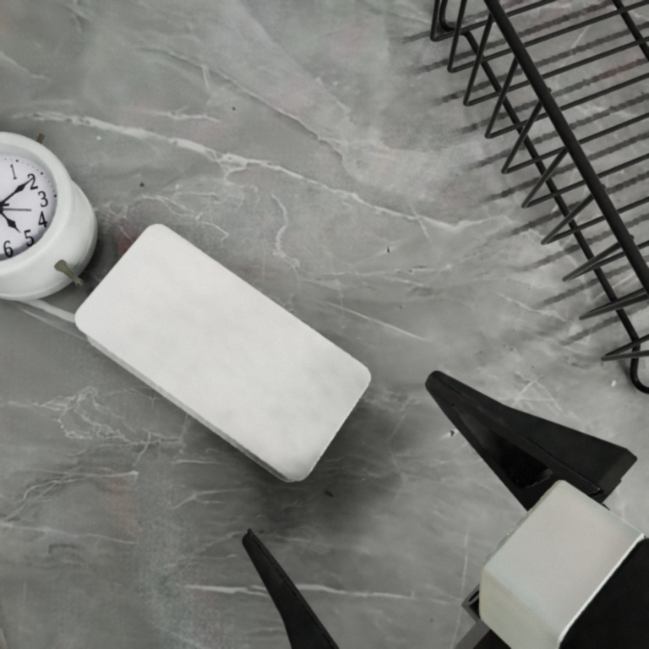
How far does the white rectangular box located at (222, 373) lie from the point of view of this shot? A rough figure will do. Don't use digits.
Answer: twenty-seven centimetres
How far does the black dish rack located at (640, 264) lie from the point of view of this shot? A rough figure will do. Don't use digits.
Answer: twenty-three centimetres
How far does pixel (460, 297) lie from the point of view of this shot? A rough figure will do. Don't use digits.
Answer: thirty-five centimetres
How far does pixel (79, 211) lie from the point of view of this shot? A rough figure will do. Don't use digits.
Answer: thirty-one centimetres
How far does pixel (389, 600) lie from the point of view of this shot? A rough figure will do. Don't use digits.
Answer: thirty-one centimetres
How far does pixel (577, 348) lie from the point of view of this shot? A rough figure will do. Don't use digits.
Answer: thirty-five centimetres
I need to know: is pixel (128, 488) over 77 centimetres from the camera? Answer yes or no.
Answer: no
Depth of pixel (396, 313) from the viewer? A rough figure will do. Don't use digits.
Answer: thirty-four centimetres
